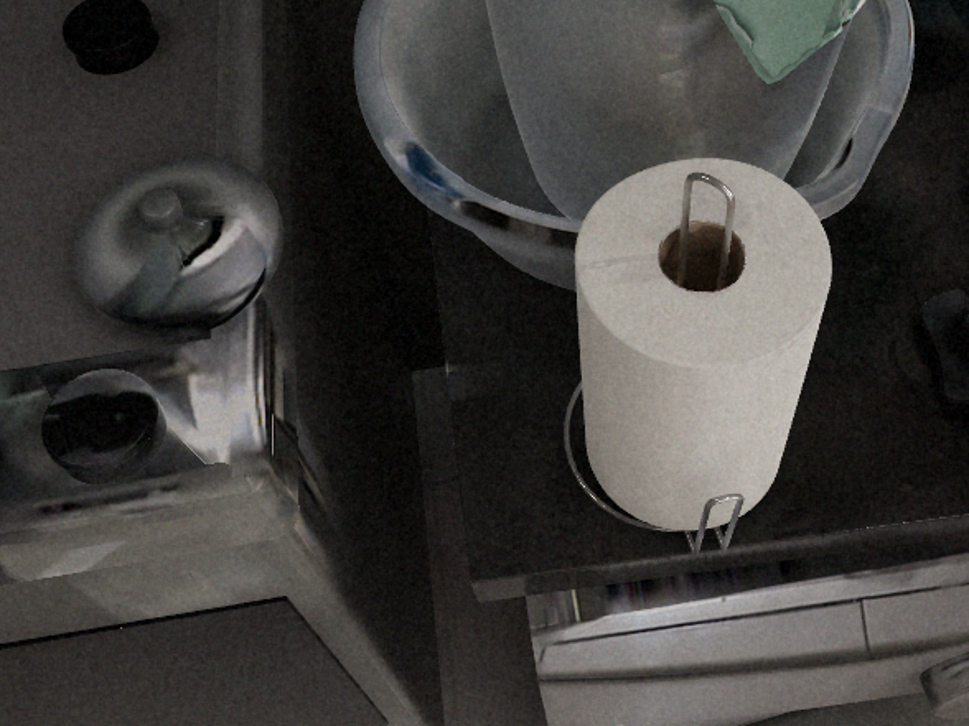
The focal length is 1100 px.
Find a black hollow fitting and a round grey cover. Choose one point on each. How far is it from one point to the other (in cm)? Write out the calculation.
Black hollow fitting: at (959, 325), depth ≈ 73.7 cm
Round grey cover: at (155, 252), depth ≈ 75.2 cm
Difference in the image plane ≈ 54.7 cm
Depth difference = 75.2 - 73.7 = 1.5 cm
Total distance = √(difference in the image plane² + depth difference²) = √(54.7² + 1.5²) = 54.7 cm
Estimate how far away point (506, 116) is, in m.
0.872
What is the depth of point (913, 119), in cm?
85.5
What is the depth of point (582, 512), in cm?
69.1
